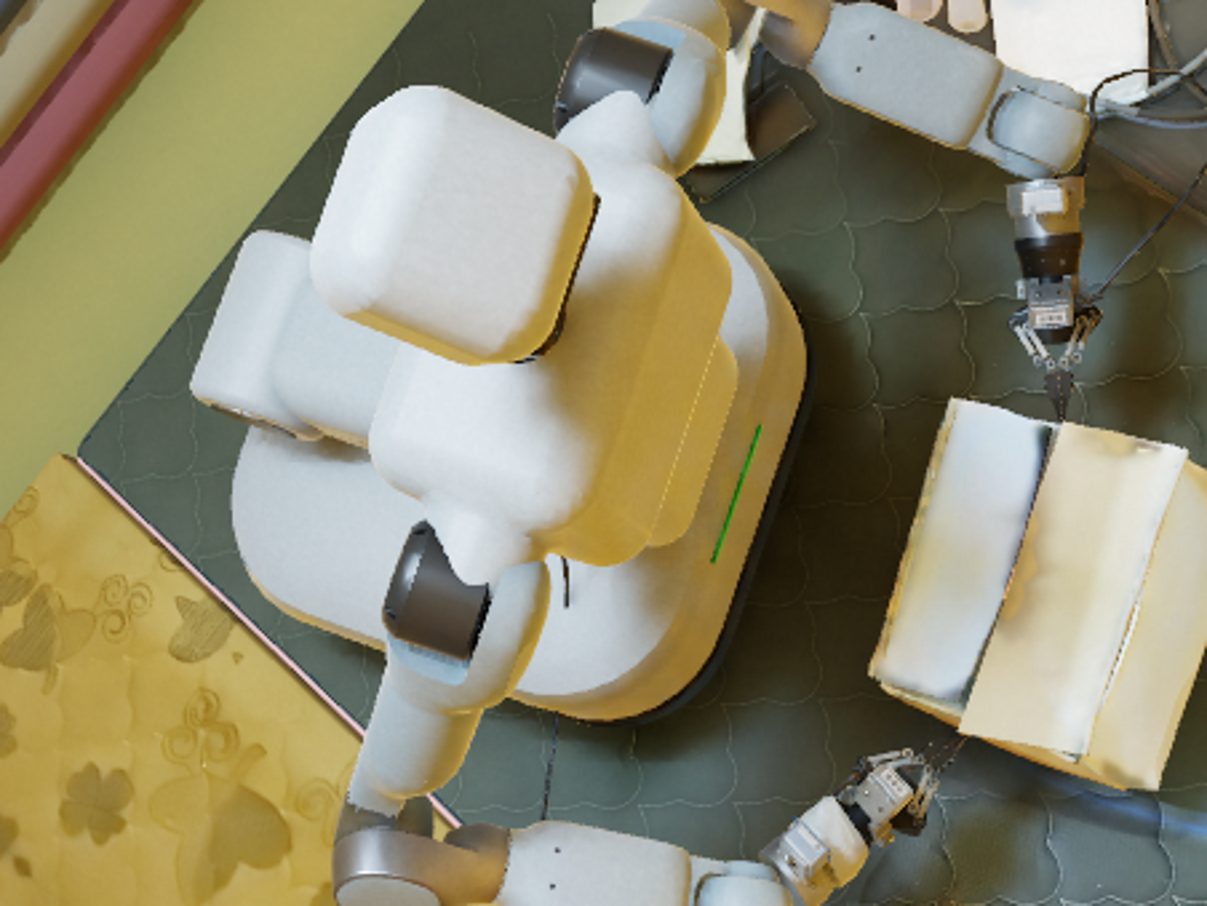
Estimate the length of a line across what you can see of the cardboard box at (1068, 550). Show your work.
Physical size ≈ 32.6 cm
Edge pixels: (1010, 750), (1103, 430)
Size in the image = √((1103 − 1010)² + (750 − 430)²) = 333 px
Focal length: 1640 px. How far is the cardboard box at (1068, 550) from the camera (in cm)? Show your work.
Depth = focal length × physical size / size in the image = 1640 × 32.6 / 333 = 160.6 cm
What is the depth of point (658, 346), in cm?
127.5
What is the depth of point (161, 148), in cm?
244.5
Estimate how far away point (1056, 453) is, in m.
1.630
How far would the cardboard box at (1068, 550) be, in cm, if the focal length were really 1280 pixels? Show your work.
Depth = focal length × physical size / size in the image = 1280 × 32.6 / 333 = 125.3 cm
